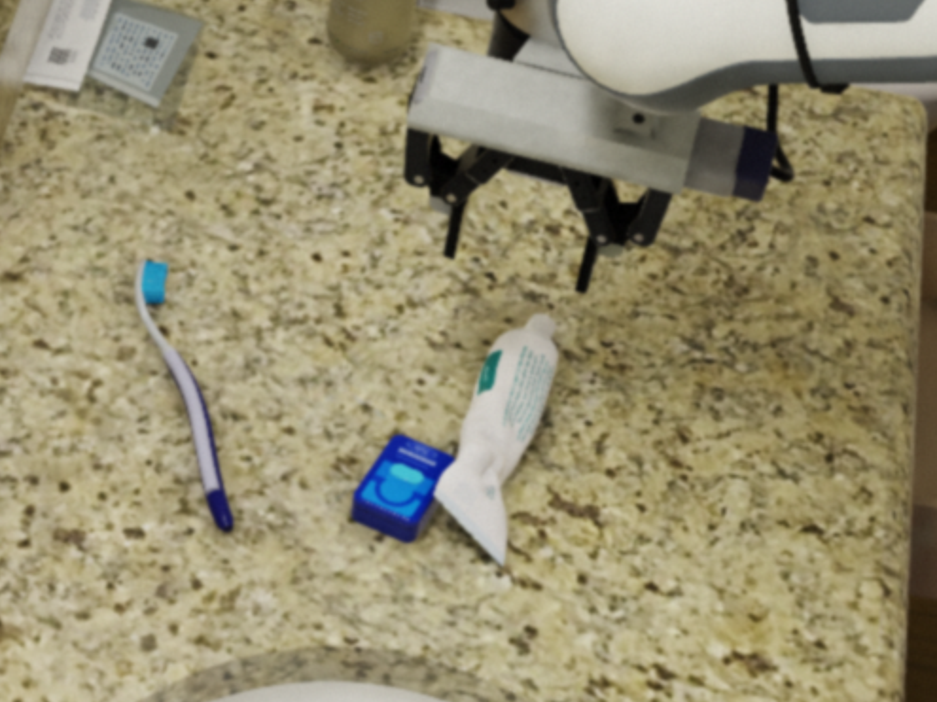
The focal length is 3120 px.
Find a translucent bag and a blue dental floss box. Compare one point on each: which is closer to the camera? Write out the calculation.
Translucent bag: at (141, 50), depth ≈ 187.5 cm
Blue dental floss box: at (390, 509), depth ≈ 162.4 cm
Depths: 162.4 < 187.5
Closer: blue dental floss box
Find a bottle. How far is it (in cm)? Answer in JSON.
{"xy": [364, 29], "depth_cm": 187.7}
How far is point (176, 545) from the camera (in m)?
1.616
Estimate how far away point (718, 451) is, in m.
1.707
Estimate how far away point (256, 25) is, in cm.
191.4
